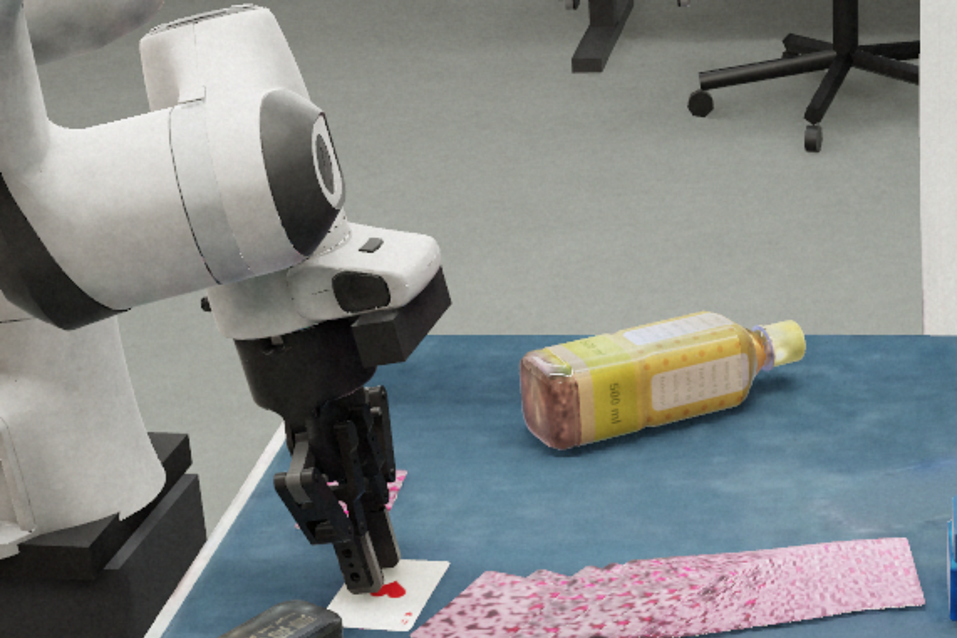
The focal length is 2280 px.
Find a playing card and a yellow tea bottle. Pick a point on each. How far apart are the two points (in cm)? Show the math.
Playing card: pixel (391, 612), depth ≈ 133.5 cm
Yellow tea bottle: pixel (669, 385), depth ≈ 154.7 cm
Difference in the image plane ≈ 21.3 cm
Depth difference = 154.7 - 133.5 = 21.2 cm
Total distance = √(difference in the image plane² + depth difference²) = √(21.3² + 21.2²) = 30.1 cm
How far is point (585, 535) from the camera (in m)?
1.420
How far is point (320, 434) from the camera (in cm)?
129.8
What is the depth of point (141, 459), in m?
1.457
